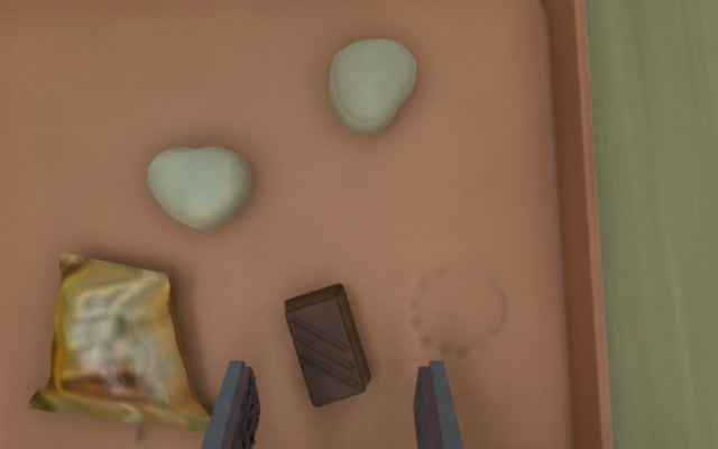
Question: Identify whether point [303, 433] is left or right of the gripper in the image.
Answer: I'm going with left.

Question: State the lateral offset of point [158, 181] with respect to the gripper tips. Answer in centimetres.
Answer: 6.0 centimetres to the left, more or less.

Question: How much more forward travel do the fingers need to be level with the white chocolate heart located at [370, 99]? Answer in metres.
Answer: Estimated 0.072 metres.

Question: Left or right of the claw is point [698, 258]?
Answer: Right, no doubt.

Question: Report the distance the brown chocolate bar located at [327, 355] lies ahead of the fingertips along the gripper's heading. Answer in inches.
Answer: Close to 0.7 inches.

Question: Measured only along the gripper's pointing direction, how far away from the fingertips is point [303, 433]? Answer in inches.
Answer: Roughly 0.4 inches ahead of the tips.

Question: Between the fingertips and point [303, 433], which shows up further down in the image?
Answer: Point [303, 433] is further down in the image.

